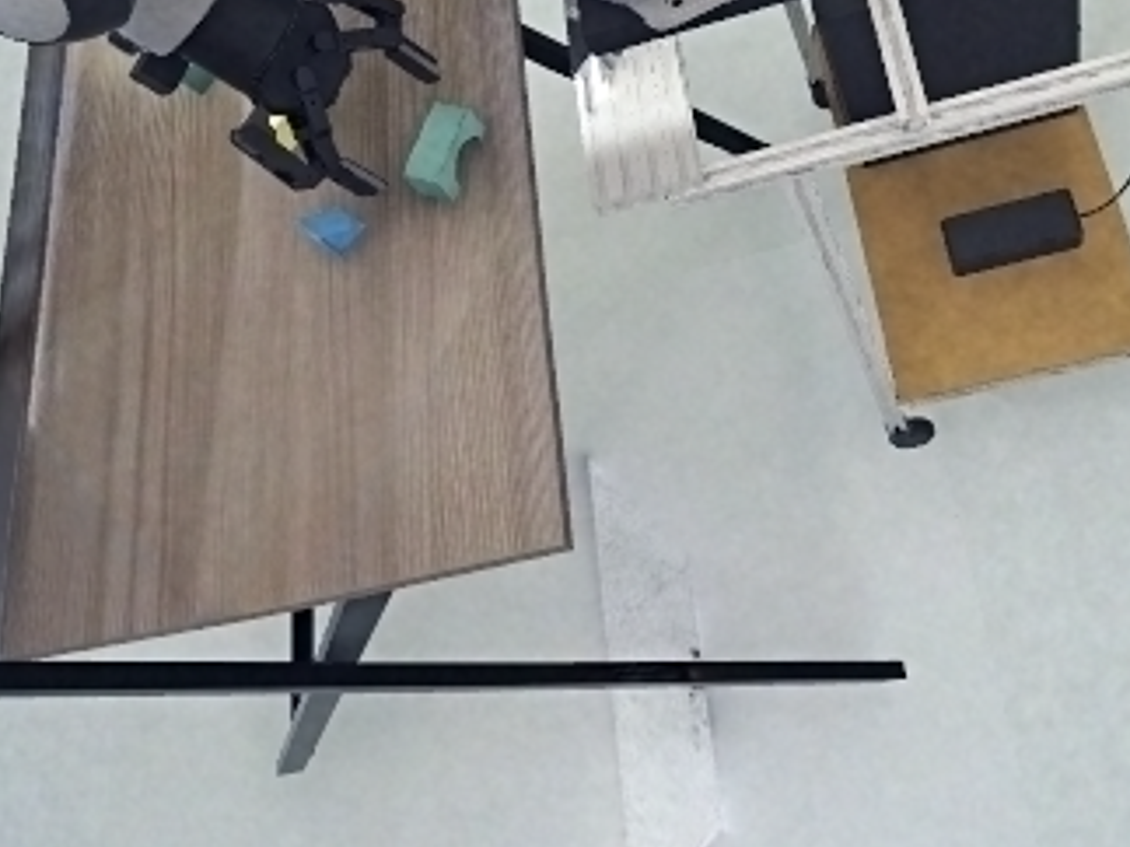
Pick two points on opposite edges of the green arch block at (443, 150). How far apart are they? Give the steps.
True size ~ 6.7 cm
Opposite edges: (424, 195), (462, 109)
Size in pixels = sqrt((462 - 424)**2 + (195 - 109)**2) = 94 px
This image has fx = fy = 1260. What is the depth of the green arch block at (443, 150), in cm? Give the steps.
Distance = focal length * true size / size in pixels = 1260 * 6.7 / 94 = 89.8 cm
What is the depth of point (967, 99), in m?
0.853
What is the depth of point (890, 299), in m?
1.375
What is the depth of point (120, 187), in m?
0.997
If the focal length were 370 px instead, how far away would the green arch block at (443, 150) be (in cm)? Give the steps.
Distance = focal length * true size / size in pixels = 370 * 6.7 / 94 = 26.4 cm
